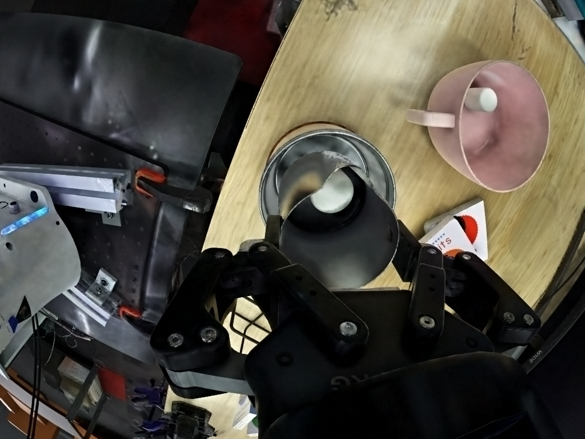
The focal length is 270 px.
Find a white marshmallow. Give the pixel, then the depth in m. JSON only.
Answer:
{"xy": [480, 97], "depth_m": 0.217}

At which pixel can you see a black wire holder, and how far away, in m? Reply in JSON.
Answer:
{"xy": [232, 322], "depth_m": 0.256}

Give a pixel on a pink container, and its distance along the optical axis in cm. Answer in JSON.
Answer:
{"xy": [515, 130], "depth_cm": 23.2}

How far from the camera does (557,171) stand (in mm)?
284

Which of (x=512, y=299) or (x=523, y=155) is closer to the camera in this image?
(x=512, y=299)

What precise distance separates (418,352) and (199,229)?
118.8 cm

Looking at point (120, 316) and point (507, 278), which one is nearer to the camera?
point (507, 278)

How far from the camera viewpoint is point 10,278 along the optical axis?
6.78 inches

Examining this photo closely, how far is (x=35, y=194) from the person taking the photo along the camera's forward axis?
234 millimetres

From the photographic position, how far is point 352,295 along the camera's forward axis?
95 millimetres

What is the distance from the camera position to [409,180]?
0.980ft

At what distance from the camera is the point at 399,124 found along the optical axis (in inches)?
10.74

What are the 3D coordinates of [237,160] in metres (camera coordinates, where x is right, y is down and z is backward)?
(-0.060, -0.064, -0.292)

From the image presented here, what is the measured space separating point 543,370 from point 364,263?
22.38 inches

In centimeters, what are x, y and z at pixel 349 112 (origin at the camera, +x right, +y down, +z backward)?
(6.0, -11.2, -26.9)

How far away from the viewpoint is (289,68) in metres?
0.25

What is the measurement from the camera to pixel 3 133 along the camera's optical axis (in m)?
0.26

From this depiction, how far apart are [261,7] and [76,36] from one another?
2.598ft

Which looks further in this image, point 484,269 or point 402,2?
point 402,2

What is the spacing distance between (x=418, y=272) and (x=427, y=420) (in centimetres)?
7.5
